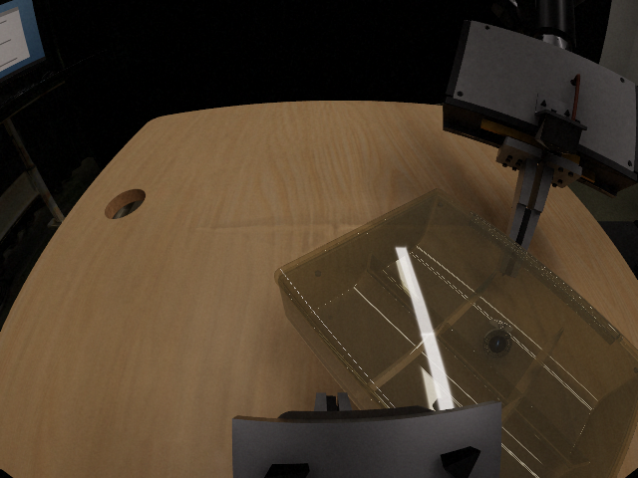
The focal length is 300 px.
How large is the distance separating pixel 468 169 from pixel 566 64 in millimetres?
168

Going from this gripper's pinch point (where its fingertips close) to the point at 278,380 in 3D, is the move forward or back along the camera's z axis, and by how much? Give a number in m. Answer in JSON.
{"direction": "forward", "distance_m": 0.034}

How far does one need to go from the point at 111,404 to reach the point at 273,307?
0.121 m

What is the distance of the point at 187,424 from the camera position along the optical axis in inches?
5.03

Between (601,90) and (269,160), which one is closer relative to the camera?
(601,90)

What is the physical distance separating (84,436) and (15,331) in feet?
0.424

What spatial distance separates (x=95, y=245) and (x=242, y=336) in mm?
175

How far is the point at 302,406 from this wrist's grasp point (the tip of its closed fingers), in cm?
3.1

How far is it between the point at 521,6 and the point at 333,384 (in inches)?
17.66

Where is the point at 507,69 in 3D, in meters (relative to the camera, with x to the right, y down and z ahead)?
(0.130, -0.117, 0.156)

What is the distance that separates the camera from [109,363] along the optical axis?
0.148 m

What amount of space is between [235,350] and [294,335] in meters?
0.035

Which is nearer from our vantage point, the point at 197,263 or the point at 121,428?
the point at 121,428

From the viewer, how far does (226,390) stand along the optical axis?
143mm

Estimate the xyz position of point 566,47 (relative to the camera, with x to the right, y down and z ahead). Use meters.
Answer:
(0.188, -0.146, 0.141)

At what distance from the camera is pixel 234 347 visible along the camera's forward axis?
16.3cm

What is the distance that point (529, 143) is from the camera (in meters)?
0.155

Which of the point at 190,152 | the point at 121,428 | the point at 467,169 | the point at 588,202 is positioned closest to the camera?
the point at 121,428

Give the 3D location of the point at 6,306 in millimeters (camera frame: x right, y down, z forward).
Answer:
(-1426, 307, 820)

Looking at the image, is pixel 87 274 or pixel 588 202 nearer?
pixel 87 274

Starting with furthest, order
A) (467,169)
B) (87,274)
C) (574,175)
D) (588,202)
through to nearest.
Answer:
(588,202) → (467,169) → (87,274) → (574,175)

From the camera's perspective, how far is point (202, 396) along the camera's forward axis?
140mm

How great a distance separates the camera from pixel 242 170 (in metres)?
0.296

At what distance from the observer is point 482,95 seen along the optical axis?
16.4cm

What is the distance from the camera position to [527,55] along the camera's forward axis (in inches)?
5.89

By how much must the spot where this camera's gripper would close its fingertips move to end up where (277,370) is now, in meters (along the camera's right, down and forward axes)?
(-0.028, 0.000, 0.038)

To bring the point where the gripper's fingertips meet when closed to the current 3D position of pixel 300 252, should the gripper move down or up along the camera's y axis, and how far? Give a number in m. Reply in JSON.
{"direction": "up", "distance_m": 0.062}
